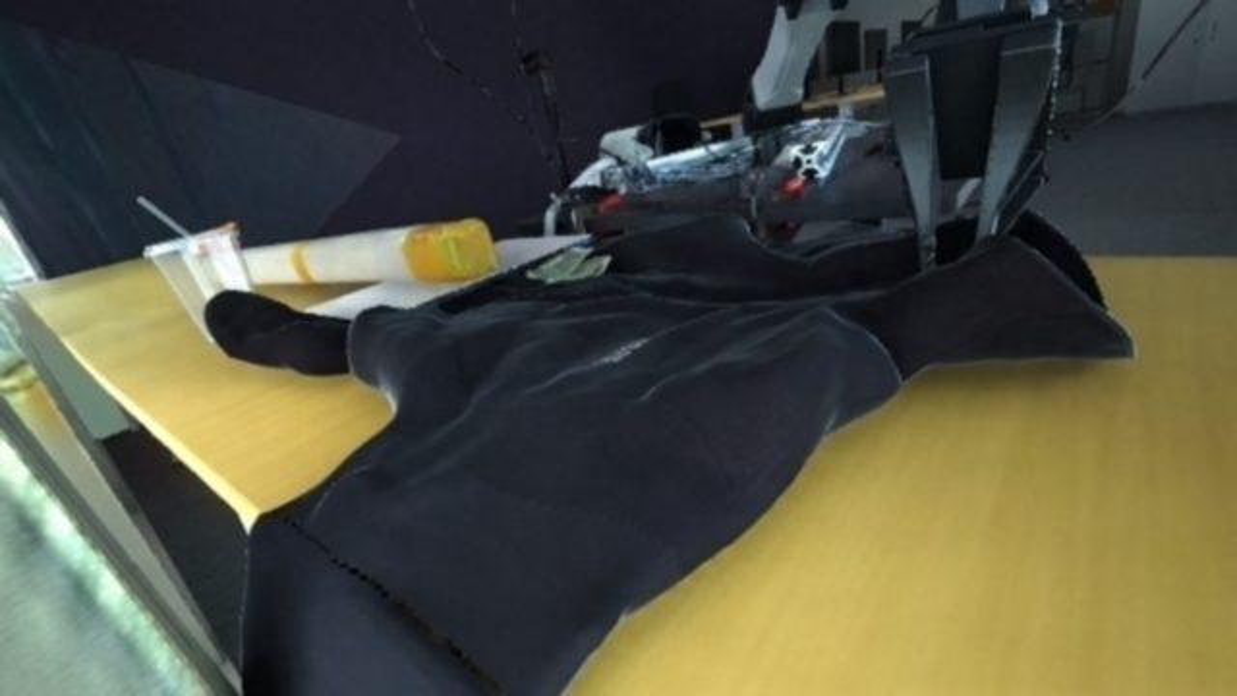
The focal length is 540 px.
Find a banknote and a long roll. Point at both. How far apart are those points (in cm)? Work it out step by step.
Banknote: pixel (565, 263), depth ≈ 58.4 cm
Long roll: pixel (285, 263), depth ≈ 80.8 cm
Difference in the image plane ≈ 44.2 cm
Depth difference = 80.8 - 58.4 = 22.4 cm
Straight-line distance = sqrt(difference in the image plane^2 + depth difference^2) = sqrt(44.2^2 + 22.4^2) = 49.6 cm
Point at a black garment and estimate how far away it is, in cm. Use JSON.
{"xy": [538, 488], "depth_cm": 22.0}
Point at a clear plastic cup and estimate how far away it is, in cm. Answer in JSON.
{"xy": [186, 244], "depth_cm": 58.6}
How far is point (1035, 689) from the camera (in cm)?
13.5
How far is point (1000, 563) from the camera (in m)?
0.169
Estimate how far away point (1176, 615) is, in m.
0.145
